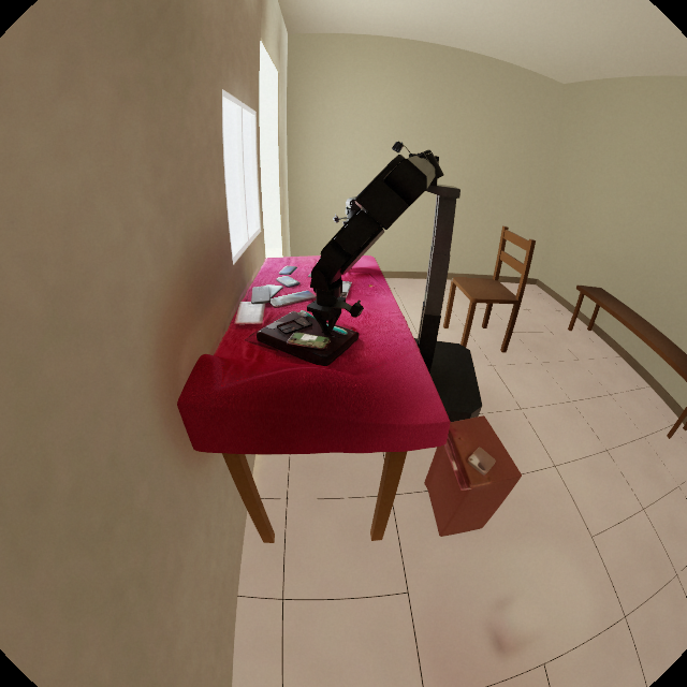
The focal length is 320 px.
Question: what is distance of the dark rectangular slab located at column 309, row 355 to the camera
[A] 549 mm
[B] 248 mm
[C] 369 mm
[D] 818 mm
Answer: D

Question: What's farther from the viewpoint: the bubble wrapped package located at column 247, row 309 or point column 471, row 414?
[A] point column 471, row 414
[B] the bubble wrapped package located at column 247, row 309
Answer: A

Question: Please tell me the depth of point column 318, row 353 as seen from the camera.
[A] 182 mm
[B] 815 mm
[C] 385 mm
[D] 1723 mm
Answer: B

